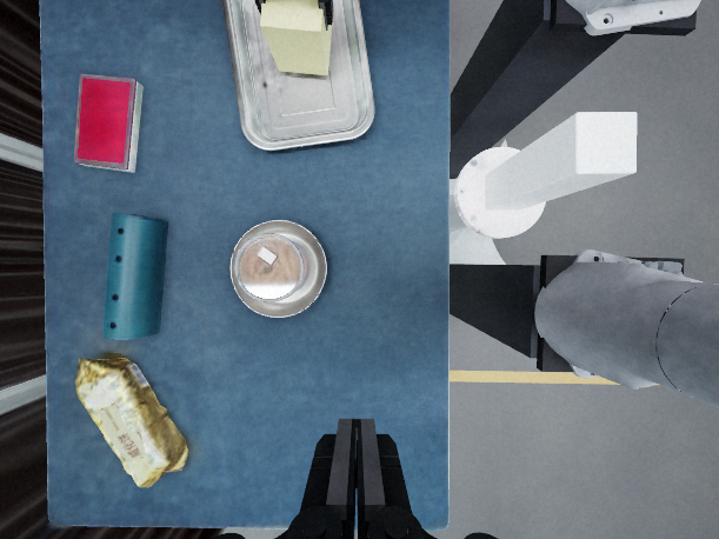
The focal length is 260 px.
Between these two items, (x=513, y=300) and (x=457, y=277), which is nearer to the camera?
(x=513, y=300)

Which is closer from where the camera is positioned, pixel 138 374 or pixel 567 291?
pixel 567 291

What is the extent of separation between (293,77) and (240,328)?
37.4cm

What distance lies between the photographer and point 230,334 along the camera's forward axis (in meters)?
0.379

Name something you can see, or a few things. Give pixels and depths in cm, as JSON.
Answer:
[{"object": "red flat box", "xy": [100, 94], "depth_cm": 35.1}, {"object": "yellow snack package", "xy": [154, 434], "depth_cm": 34.7}, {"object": "yellow cube", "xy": [287, 12], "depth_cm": 28.5}, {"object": "teal half-cylinder", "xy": [130, 318], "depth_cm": 33.9}]

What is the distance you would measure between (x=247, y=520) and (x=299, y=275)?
38.7 cm

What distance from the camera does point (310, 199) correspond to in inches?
14.74

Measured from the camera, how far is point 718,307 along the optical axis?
21.0 centimetres

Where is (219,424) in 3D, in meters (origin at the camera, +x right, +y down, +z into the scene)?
(-0.207, 0.228, 0.382)

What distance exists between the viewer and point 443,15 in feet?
1.213

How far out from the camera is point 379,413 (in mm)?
385

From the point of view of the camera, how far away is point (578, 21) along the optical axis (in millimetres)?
363

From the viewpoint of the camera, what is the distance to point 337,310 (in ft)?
1.246

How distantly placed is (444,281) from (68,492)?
2.085 ft

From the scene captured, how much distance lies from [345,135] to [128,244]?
320 millimetres

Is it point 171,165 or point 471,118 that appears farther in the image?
point 471,118

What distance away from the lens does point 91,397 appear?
1.099 ft

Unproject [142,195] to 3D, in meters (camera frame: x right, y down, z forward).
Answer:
(-0.314, -0.107, 0.371)
